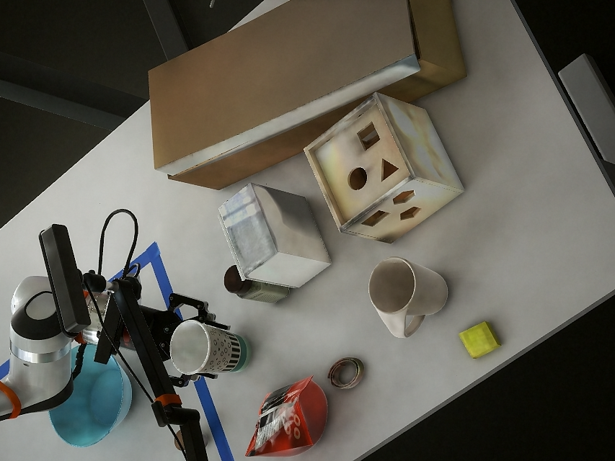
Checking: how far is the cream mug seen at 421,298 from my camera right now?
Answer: 7.4 ft
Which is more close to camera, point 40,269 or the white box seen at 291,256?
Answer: the white box seen at 291,256
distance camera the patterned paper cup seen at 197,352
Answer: 8.3 ft
